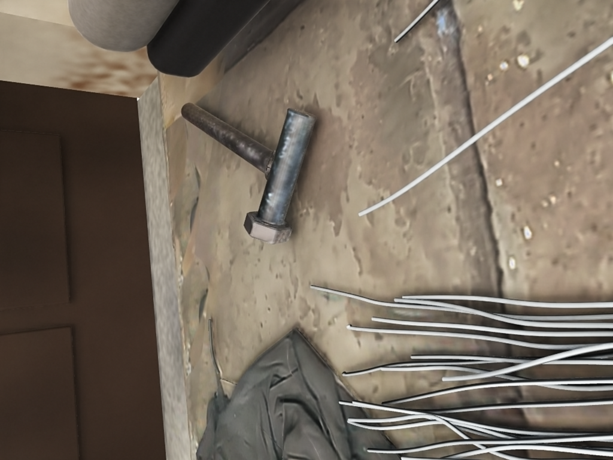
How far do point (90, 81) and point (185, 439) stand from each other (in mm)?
714

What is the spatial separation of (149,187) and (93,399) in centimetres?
42.8

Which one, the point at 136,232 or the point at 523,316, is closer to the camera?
the point at 523,316

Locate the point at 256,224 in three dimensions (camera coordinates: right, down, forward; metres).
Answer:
(-0.052, -0.006, 0.519)

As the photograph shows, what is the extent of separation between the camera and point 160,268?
1.020m

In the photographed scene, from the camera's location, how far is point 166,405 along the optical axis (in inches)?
39.67

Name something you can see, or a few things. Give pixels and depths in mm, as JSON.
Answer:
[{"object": "single silver wire", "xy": [373, 208], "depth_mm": 348}, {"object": "dark steel bolt hammer", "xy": [269, 231], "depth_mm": 519}]

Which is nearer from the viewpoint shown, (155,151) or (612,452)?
(612,452)

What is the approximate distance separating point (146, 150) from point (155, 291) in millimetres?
300

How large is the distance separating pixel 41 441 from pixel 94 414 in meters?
0.095

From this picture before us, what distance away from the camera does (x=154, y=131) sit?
3.376ft

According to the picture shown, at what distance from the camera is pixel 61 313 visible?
939 millimetres

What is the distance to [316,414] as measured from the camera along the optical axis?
1.719 ft

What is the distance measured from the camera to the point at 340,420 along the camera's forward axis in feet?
1.614

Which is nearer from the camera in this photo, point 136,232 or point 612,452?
point 612,452

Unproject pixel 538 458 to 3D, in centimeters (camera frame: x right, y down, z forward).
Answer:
(14.7, 14.5, 31.9)

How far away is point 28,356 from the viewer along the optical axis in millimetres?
886

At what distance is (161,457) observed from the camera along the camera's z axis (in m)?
0.998
